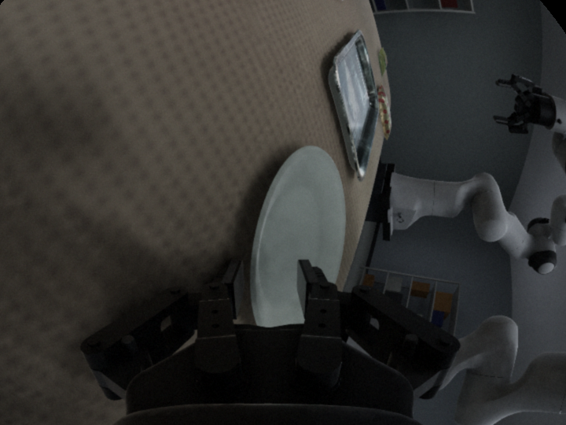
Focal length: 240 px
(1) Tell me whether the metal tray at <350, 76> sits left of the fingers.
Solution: Nope.
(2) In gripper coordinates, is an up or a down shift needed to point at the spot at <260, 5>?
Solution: up
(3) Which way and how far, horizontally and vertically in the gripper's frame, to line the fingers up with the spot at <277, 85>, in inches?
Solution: 0.2 right, then 5.4 up
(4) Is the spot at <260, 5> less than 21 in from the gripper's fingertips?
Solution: Yep.
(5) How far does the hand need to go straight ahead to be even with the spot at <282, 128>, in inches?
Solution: 2.4
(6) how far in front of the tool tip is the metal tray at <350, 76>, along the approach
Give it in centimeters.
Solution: 23.2
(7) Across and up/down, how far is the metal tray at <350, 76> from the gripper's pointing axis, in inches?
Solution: 5.0 right, then 9.0 up
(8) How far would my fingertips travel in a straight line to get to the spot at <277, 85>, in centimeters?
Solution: 14.9
